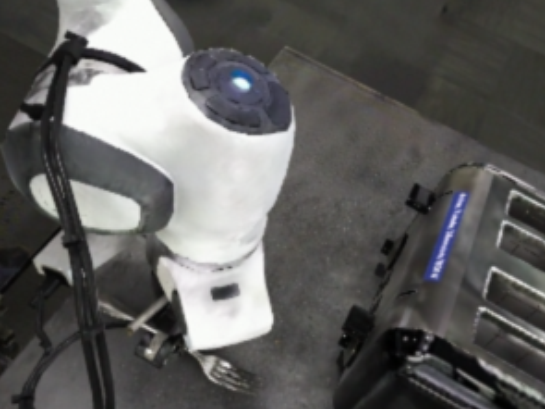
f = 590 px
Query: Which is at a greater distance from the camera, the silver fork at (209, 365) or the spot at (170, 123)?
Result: The silver fork at (209, 365).
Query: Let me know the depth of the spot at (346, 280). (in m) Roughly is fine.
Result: 0.73 m.
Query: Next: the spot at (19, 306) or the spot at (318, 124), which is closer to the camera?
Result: The spot at (318, 124).
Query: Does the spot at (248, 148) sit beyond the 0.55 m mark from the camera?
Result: No.
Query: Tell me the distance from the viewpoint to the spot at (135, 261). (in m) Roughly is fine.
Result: 0.68 m.
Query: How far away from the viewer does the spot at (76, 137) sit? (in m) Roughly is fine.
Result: 0.34 m.
